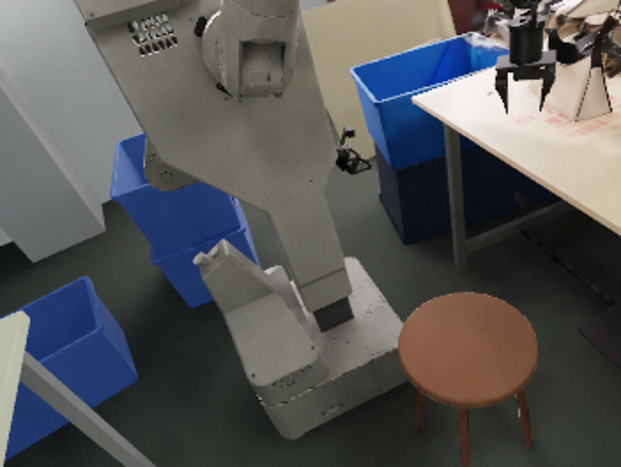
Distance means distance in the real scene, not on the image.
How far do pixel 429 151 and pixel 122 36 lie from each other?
1270 millimetres

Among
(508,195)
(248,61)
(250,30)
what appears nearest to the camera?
(250,30)

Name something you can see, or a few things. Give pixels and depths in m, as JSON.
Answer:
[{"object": "beige bag", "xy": [604, 2], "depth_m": 1.375}, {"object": "stool", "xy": [473, 340], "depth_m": 0.987}]

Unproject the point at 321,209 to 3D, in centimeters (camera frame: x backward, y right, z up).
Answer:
(-115.6, 3.6, 5.5)

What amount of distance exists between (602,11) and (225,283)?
148.9cm

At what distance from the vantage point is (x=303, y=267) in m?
1.235

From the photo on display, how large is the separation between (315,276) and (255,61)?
0.667 metres

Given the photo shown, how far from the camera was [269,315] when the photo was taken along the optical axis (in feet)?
4.209

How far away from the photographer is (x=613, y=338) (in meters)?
1.303

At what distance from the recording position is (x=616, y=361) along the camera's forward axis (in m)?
1.252

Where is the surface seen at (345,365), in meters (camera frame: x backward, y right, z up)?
(-1.303, 0.116, -0.410)

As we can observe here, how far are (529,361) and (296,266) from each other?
2.105 feet

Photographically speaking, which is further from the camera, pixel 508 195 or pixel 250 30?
pixel 508 195

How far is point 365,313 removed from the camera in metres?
1.446

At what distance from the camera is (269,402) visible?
1.257 metres

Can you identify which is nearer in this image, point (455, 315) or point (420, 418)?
point (455, 315)

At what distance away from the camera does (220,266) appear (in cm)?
120.8

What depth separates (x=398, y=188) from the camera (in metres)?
1.905
